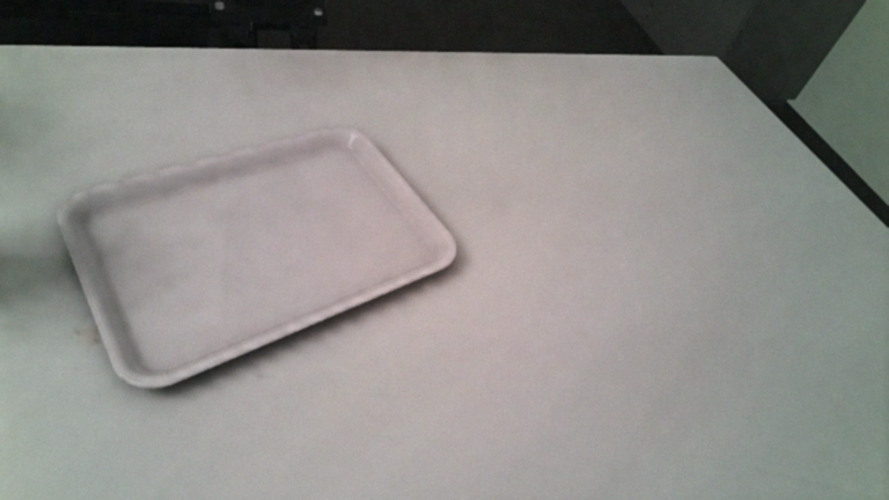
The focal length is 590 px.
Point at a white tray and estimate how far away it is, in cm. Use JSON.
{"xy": [233, 257], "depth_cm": 44.6}
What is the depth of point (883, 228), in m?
0.624
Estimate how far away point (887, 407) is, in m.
0.463
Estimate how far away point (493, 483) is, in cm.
36.9
